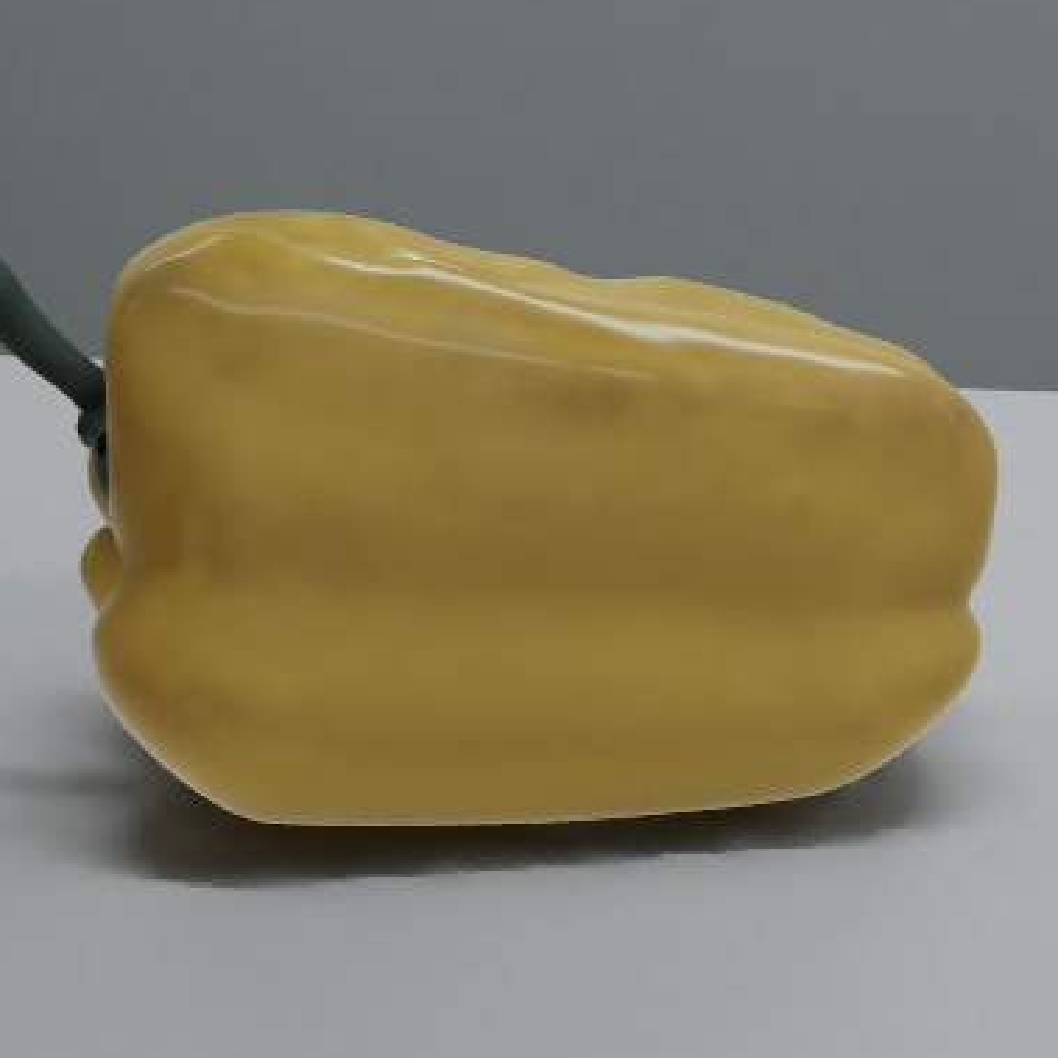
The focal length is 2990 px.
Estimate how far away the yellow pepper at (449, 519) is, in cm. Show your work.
Actual size ≈ 8.3 cm
Endpoints: (103, 519), (993, 519)
Size in pixels = 993 − 103 = 890 px
Depth = focal length × actual size ÷ size in pixels = 2990 × 8.3 ÷ 890 = 27.9 cm
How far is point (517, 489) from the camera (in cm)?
26.7
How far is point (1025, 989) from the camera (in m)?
0.254
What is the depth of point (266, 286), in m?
0.265
